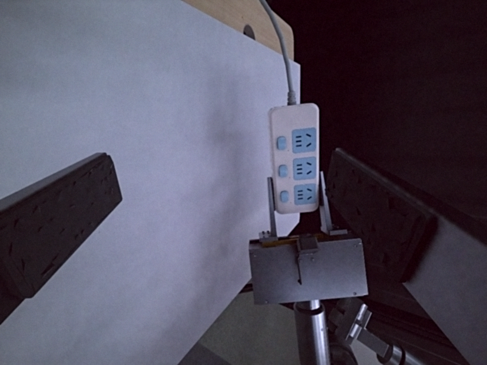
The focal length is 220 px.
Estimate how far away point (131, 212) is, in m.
0.240
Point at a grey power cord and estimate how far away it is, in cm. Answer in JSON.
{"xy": [266, 5], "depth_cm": 28.9}
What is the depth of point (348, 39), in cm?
134.9
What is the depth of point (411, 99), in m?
1.267
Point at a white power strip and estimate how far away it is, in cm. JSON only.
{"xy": [296, 135], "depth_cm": 30.4}
